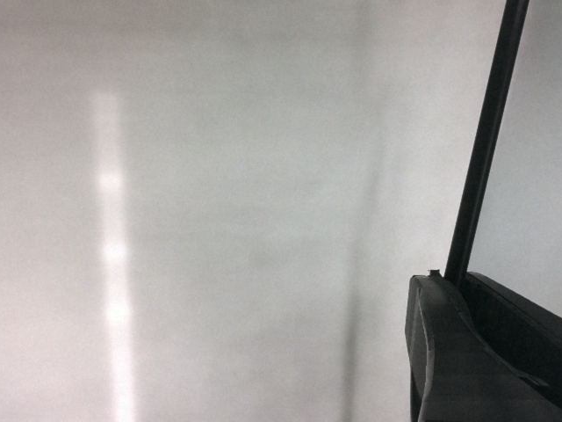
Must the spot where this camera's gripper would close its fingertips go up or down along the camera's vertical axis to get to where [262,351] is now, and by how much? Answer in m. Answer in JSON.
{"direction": "down", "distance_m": 0.024}

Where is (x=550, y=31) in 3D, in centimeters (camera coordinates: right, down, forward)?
(8.8, -5.9, 13.3)

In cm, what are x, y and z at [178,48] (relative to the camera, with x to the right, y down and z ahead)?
(-2.3, -3.6, 9.1)

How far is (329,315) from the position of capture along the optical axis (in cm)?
15.2

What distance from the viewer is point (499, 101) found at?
0.08 metres

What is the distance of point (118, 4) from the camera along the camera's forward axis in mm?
83

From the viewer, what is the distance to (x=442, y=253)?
0.17 m

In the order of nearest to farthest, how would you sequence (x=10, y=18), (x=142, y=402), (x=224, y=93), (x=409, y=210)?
(x=10, y=18) → (x=224, y=93) → (x=142, y=402) → (x=409, y=210)

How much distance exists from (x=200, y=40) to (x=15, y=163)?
4.7 centimetres

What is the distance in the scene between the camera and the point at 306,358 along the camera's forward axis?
156 millimetres

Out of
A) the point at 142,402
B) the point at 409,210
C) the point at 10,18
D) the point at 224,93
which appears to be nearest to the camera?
the point at 10,18

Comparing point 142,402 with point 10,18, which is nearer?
point 10,18

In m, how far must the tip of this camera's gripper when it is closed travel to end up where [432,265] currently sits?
0.06

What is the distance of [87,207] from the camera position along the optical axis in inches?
3.76

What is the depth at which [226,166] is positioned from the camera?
0.355 feet

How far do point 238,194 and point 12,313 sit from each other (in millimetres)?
61

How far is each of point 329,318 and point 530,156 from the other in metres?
0.09

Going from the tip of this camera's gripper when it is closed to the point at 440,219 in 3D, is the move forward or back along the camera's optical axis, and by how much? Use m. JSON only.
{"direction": "forward", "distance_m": 0.047}

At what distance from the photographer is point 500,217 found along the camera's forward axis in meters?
0.16

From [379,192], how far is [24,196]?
10.3cm

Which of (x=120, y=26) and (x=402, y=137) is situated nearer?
(x=120, y=26)

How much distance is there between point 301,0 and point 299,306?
95 mm

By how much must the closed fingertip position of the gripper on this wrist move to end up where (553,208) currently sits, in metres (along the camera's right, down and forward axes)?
(0.051, -0.026, 0.028)

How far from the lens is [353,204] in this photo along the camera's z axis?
0.14 metres

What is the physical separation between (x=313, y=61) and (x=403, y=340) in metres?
0.13

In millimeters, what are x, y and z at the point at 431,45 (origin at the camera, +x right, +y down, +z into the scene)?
(46, -51, 125)

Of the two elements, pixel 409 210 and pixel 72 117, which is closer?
pixel 72 117
